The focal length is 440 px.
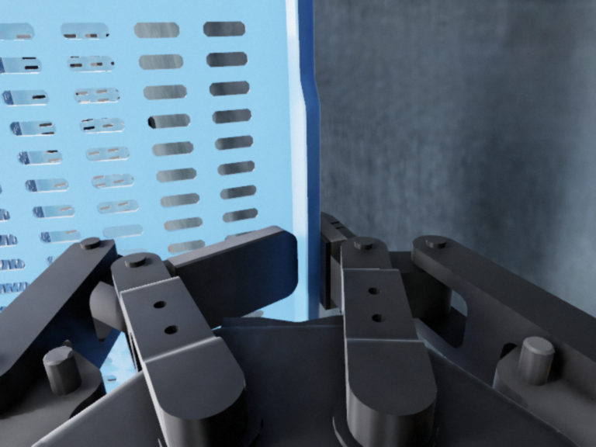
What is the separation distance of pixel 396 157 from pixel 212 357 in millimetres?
184

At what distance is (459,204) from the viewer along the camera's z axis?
202 millimetres

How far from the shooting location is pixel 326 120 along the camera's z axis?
0.279 m

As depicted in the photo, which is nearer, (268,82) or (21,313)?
(21,313)

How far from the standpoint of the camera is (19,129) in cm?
32.3

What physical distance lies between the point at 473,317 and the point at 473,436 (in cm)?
4.1

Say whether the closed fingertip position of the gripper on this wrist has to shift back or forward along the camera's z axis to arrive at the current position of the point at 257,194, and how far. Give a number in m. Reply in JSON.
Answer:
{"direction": "back", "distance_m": 0.024}

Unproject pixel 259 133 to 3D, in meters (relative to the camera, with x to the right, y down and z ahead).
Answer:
(-0.011, -0.026, 0.125)

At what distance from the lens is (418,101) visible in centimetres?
20.6

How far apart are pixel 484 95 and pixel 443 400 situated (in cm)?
14.1

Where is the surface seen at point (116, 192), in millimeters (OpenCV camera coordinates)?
(-49, -9, 120)

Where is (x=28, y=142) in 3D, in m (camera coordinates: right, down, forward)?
(-0.068, -0.020, 0.111)

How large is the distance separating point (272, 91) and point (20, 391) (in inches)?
3.53

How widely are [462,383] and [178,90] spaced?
55.2cm

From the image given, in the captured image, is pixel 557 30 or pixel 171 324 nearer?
pixel 171 324

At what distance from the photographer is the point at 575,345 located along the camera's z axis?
0.078 m

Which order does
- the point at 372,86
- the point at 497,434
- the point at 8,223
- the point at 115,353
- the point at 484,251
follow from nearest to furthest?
the point at 497,434 → the point at 8,223 → the point at 115,353 → the point at 484,251 → the point at 372,86

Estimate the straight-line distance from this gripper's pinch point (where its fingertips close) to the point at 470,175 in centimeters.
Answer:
8.7

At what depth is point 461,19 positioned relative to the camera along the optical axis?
6.85 inches

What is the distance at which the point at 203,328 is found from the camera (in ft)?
0.252

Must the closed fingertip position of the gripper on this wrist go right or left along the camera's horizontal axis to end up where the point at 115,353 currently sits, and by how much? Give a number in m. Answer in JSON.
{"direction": "left", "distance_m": 0.058}

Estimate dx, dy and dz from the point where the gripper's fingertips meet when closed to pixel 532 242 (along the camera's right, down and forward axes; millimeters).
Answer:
(93, 5, 19)

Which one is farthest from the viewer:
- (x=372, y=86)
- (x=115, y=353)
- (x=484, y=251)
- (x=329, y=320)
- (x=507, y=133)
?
(x=372, y=86)

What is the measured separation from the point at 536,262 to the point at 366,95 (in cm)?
12.0

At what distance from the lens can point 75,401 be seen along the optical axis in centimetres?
7.9

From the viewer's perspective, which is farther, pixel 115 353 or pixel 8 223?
pixel 115 353

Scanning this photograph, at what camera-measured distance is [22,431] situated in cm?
7.3
